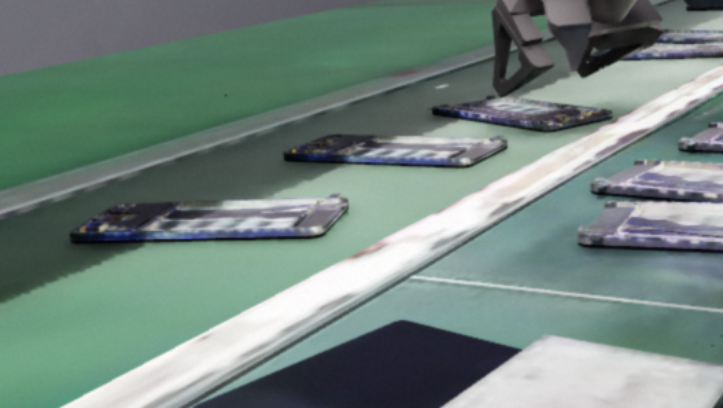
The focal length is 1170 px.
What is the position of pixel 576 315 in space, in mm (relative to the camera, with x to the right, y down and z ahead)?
(96, 50, 522)

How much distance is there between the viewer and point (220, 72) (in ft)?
4.990

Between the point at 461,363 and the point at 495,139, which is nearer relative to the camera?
the point at 461,363

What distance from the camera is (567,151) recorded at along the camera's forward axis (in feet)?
2.793

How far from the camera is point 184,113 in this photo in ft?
3.949

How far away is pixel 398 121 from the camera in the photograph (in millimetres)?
1061

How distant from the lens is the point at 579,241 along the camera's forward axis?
24.48 inches

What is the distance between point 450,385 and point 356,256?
0.970 feet

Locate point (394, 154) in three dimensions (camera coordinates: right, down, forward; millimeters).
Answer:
(25, -38, 895)

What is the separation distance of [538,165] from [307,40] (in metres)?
1.053

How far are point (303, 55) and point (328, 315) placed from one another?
1112mm

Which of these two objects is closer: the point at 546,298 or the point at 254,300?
the point at 546,298

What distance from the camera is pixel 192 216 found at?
0.755m

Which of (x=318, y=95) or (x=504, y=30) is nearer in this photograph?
(x=504, y=30)

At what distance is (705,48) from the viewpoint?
1.303 meters

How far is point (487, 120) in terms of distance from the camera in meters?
1.007

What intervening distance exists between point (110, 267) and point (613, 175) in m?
0.334
